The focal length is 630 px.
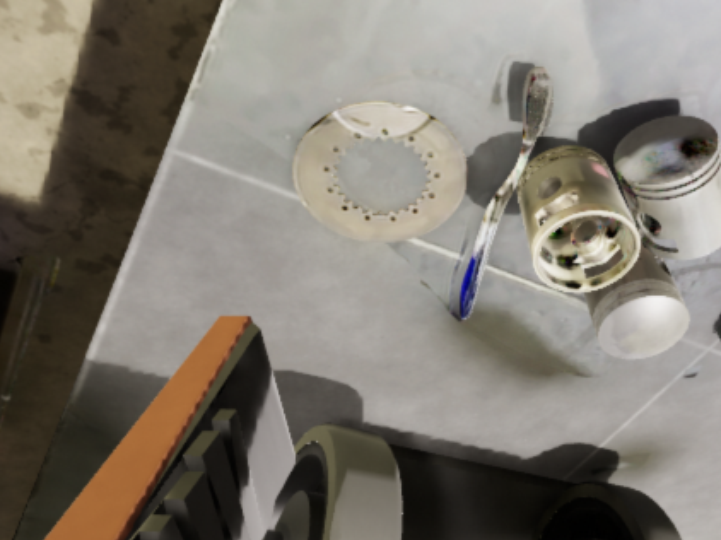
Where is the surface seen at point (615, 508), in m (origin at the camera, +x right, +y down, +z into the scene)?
(0.217, 0.198, 0.514)

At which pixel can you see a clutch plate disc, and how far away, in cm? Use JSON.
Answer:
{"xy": [373, 120], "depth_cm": 33.4}

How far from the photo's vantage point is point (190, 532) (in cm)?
7.5

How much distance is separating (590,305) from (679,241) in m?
0.075

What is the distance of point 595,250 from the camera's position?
327 mm

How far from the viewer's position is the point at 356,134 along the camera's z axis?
0.341 metres

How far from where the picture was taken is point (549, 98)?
0.984ft

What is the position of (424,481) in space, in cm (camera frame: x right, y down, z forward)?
(6.4, 17.7, 56.7)

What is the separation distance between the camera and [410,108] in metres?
0.327

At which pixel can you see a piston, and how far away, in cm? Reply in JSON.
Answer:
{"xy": [585, 238], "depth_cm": 34.3}

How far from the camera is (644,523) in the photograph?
48.5cm

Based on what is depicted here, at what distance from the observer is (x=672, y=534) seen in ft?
1.593

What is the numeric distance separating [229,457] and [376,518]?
346mm

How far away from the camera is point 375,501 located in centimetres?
41.1
